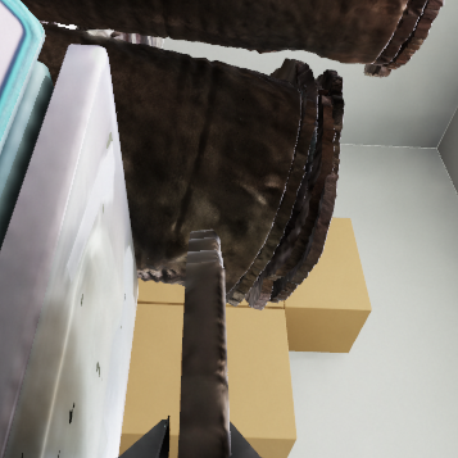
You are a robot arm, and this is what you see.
Input: So how far away from us is the whitish weighing tray @ (57, 421) in this picture?
Output: 6.9 inches
Input: fingertips—the dark brown cylinder @ (187, 175) distance?
Output: 9.1 inches
Input: The gripper must shift which way to line up with the whitish weighing tray @ (57, 421), left or right?
Output: left
